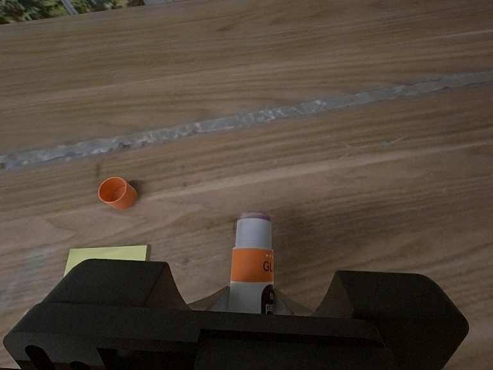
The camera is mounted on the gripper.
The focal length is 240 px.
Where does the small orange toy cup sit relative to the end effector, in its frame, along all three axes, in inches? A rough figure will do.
left by 5, up by 1, forward by 4
